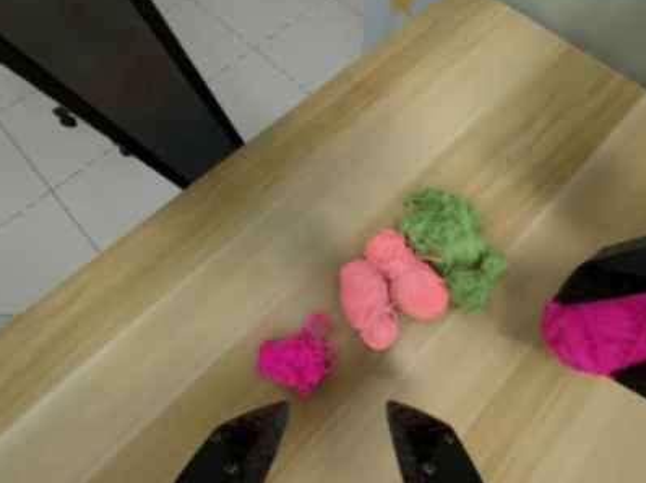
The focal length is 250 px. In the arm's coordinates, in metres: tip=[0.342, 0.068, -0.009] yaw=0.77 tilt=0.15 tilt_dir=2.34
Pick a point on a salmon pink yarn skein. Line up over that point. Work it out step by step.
Salmon pink yarn skein: at (364, 287)
Going straight down, the gripper lands at: (342, 374)
Gap right in the picture ≈ 0.022 m
Gap up in the picture ≈ 0.084 m
Picture right, in the arm's axes = (cos(yaw), sin(yaw)) = (cos(0.77), sin(0.77)) = (0.718, 0.696)
Picture up, in the arm's axes = (-sin(yaw), cos(yaw)) = (-0.696, 0.718)
Move = gap right × picture right + gap up × picture up = 0.022 × (0.718, 0.696) + 0.084 × (-0.696, 0.718) = (-0.043, 0.076) m
Goal = tip + move = (0.342, 0.068) + (-0.043, 0.076) = (0.299, 0.144) m
Length of the move = √((-0.043)² + 0.076²) = 0.087 m
Lined up before moving (within 0.02 m)? 0.087 ≥ 0.02, so no
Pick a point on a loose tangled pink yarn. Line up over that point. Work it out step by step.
Loose tangled pink yarn: at (294, 367)
Going straight down, the gripper lands at: (342, 374)
Gap right in the picture ≈ -0.043 m
Gap up in the picture ≈ 0.013 m
Picture right, in the arm's axes = (cos(yaw), sin(yaw)) = (cos(0.77), sin(0.77)) = (0.718, 0.696)
Picture up, in the arm's axes = (-sin(yaw), cos(yaw)) = (-0.696, 0.718)
Move = gap right × picture right + gap up × picture up = -0.043 × (0.718, 0.696) + 0.013 × (-0.696, 0.718) = (-0.040, -0.021) m
Goal = tip + move = (0.342, 0.068) + (-0.040, -0.021) = (0.302, 0.047) m
Length of the move = √((-0.040)² + (-0.021)²) = 0.045 m
Lined up before moving (within 0.02 m)? 0.045 ≥ 0.02, so no
